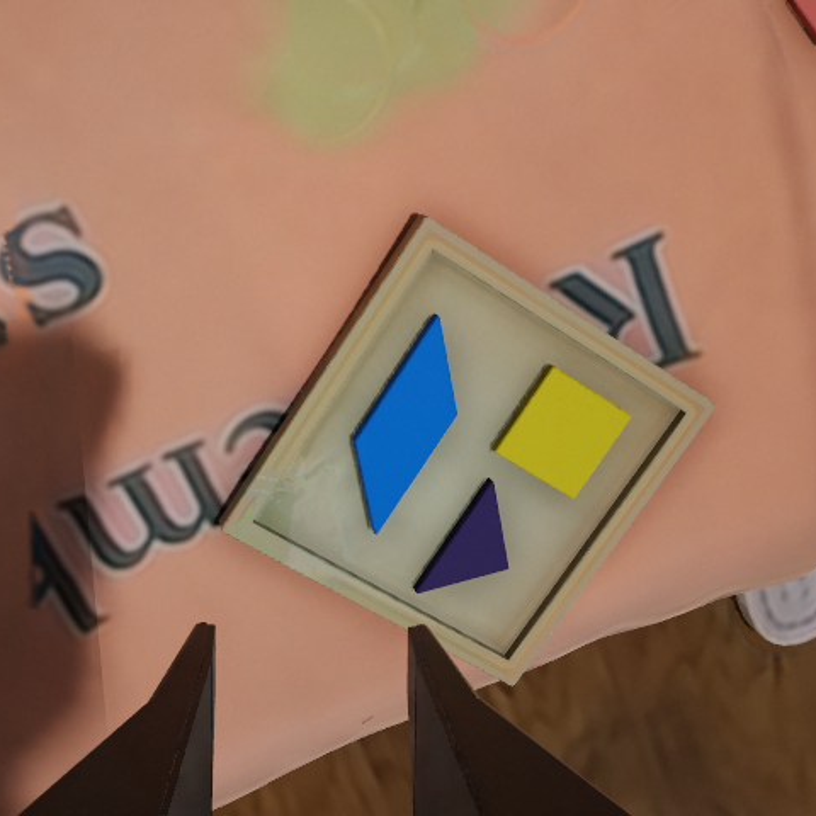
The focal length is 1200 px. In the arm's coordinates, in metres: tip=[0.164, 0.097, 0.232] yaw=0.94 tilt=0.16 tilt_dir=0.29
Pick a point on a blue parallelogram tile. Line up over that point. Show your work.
Blue parallelogram tile: pixel (391, 419)
Going straight down, the gripper lands at: (226, 403)
Error right in the picture ≈ 0.047 m
Error up in the picture ≈ -0.004 m
Picture right, in the arm's axes = (cos(yaw), sin(yaw)) = (cos(0.94), sin(0.94)) = (0.590, 0.808)
Picture up, in the arm's axes = (-sin(yaw), cos(yaw)) = (-0.808, 0.590)
Move = error right · picture right + error up · picture up = 0.047 · (0.590, 0.808) + (-0.004) · (-0.808, 0.590) = (0.031, 0.036) m
Goal = tip + move = (0.164, 0.097) + (0.031, 0.036) = (0.195, 0.133) m
Distance to move = √(0.031² + 0.036²) = 0.048 m
Lined up before moving (within 0.02 m)? 0.048 ≥ 0.02, so no
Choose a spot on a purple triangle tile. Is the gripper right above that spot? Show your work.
Purple triangle tile: pixel (453, 561)
Going straight down, the gripper lands at: (226, 403)
Error right in the picture ≈ 0.066 m
Error up in the picture ≈ -0.050 m
Picture right, in the arm's axes = (cos(yaw), sin(yaw)) = (cos(0.94), sin(0.94)) = (0.590, 0.808)
Picture up, in the arm's axes = (-sin(yaw), cos(yaw)) = (-0.808, 0.590)
Move = error right · picture right + error up · picture up = 0.066 · (0.590, 0.808) + (-0.050) · (-0.808, 0.590) = (0.079, 0.024) m
Goal = tip + move = (0.164, 0.097) + (0.079, 0.024) = (0.243, 0.121) m
Distance to move = √(0.079² + 0.024²) = 0.083 m
Lined up (within 0.02 m)? 0.083 ≥ 0.02, so no
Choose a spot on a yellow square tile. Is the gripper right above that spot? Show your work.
Yellow square tile: pixel (556, 425)
Going straight down, the gripper lands at: (226, 403)
Error right in the picture ≈ 0.095 m
Error up in the picture ≈ -0.008 m
Picture right, in the arm's axes = (cos(yaw), sin(yaw)) = (cos(0.94), sin(0.94)) = (0.590, 0.808)
Picture up, in the arm's axes = (-sin(yaw), cos(yaw)) = (-0.808, 0.590)
Move = error right · picture right + error up · picture up = 0.095 · (0.590, 0.808) + (-0.008) · (-0.808, 0.590) = (0.063, 0.072) m
Goal = tip + move = (0.164, 0.097) + (0.063, 0.072) = (0.227, 0.169) m
Distance to move = √(0.063² + 0.072²) = 0.096 m
Lined up (within 0.02 m)? 0.096 ≥ 0.02, so no
